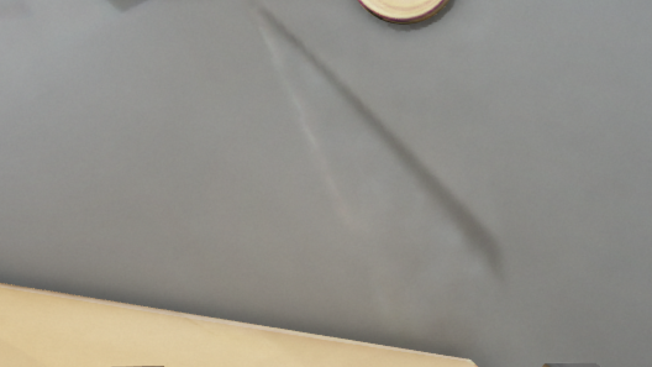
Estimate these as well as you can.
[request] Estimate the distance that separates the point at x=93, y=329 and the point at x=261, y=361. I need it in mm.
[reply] That's roughly 59 mm.
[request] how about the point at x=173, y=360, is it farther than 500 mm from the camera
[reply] No.
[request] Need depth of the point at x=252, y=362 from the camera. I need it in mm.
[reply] The camera is 295 mm from the point at x=252, y=362.
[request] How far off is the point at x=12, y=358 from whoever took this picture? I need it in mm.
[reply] The point at x=12, y=358 sits about 264 mm away.
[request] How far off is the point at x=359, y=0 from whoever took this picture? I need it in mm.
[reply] Depth: 334 mm.
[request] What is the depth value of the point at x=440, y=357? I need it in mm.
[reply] That's 334 mm.
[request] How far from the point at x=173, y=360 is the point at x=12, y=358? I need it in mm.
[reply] Looks like 49 mm.
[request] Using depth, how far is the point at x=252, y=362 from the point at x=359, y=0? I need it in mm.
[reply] 136 mm
